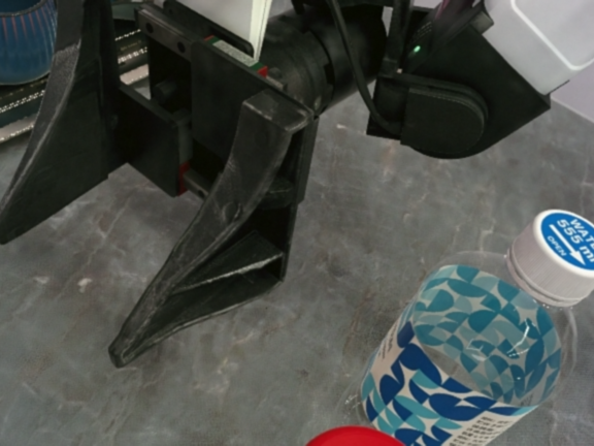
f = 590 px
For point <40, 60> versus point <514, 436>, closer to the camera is point <514, 436>.
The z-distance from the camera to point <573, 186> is 55.3 centimeters.
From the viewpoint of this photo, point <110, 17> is 25.4 centimeters away.
